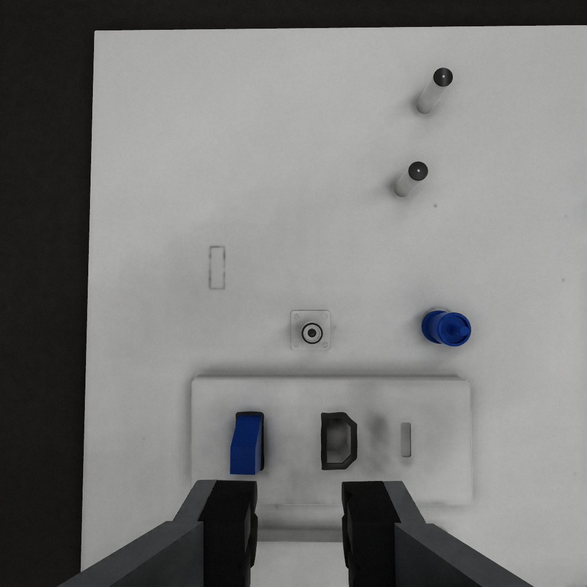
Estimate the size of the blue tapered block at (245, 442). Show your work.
Real size ~ 2.2 cm
Edges: (245, 474), (246, 415)
Size in pixels = sqrt((246 - 245)**2 + (474 - 415)**2) = 59 px
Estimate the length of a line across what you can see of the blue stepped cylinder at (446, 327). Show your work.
Real size ~ 1.3 cm
Edges: (444, 344), (448, 312)
Size in pixels = sqrt((448 - 444)**2 + (344 - 312)**2) = 32 px
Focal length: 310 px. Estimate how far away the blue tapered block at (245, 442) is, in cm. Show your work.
Depth = focal length * real size / size in pixels = 310 * 2.2 / 59 = 11.6 cm
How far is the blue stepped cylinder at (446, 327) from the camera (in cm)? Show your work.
Depth = focal length * real size / size in pixels = 310 * 1.3 / 32 = 12.6 cm
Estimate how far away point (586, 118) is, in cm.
14.3
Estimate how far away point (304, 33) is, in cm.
14.6
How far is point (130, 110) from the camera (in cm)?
14.6
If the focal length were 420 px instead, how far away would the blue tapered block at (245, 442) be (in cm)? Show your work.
Depth = focal length * real size / size in pixels = 420 * 2.2 / 59 = 15.7 cm
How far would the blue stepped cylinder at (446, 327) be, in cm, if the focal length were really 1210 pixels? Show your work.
Depth = focal length * real size / size in pixels = 1210 * 1.3 / 32 = 49.2 cm
